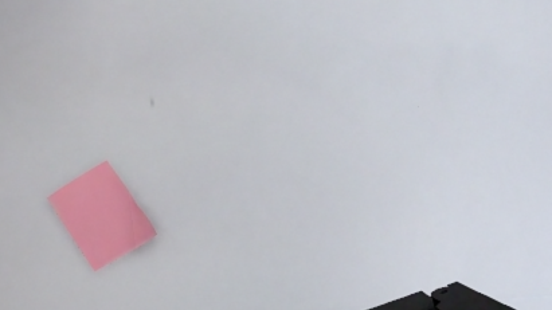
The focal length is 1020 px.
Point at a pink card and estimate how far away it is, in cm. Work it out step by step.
Location: (94, 195)
Edges: (76, 177), (126, 253)
Size in the image = √((126 - 76)² + (253 - 177)²) = 91 px
Actual size ≈ 6.5 cm
Depth = focal length × actual size / size in the image = 1020 × 6.5 / 91 = 72.9 cm
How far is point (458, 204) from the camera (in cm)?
77.8
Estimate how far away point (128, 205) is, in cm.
72.6
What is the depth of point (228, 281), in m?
0.728
